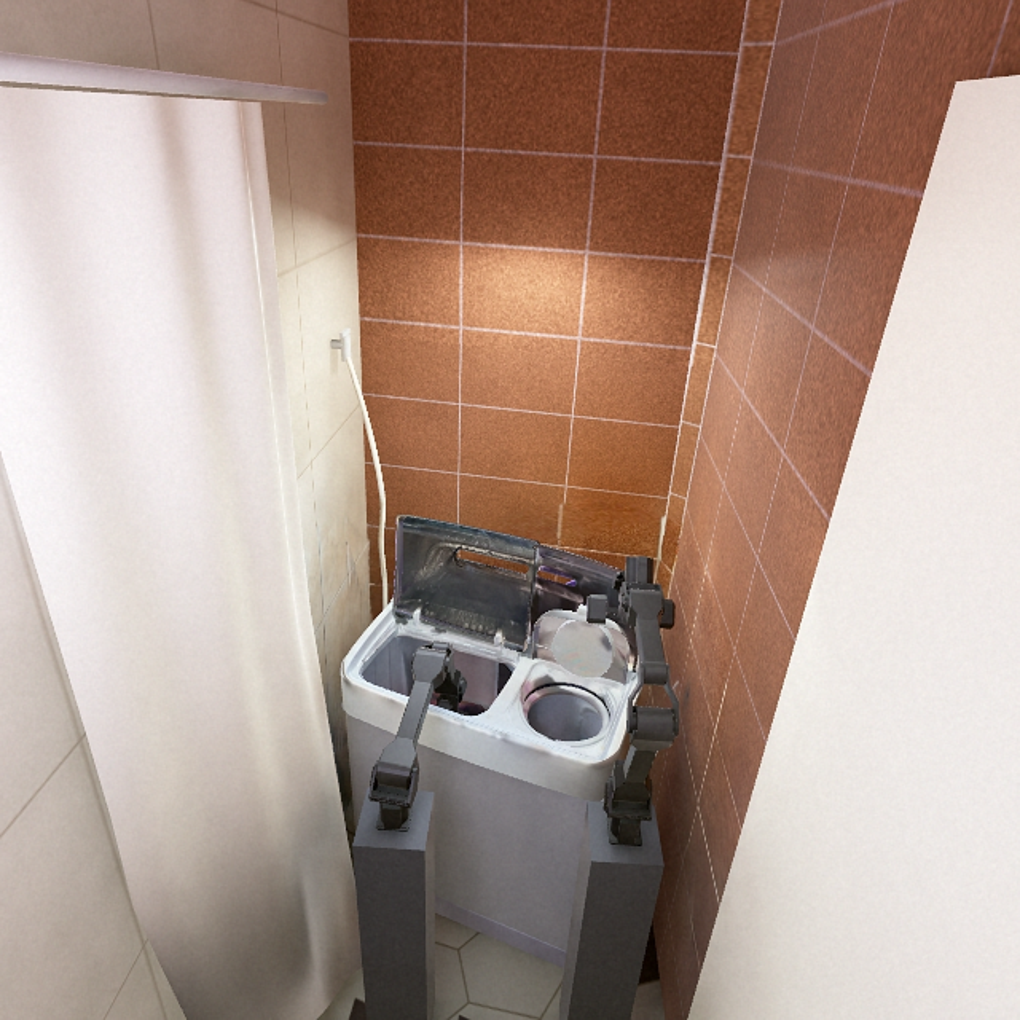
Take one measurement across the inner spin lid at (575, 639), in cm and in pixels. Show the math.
Real span ≈ 24.7 cm
Endpoints: (534, 632), (631, 649)
Span in the image = sqrt((631 - 534)^2 + (649 - 632)^2) = 98 px
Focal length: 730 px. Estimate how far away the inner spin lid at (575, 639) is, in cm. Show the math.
Distance = focal length * real span / span in the image = 730 * 24.7 / 98 = 184.0 cm
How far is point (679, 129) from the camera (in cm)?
167.5
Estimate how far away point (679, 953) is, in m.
1.775
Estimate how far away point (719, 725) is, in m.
1.571
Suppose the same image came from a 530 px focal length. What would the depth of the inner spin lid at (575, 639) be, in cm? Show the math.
Distance = focal length * real span / span in the image = 530 * 24.7 / 98 = 133.6 cm
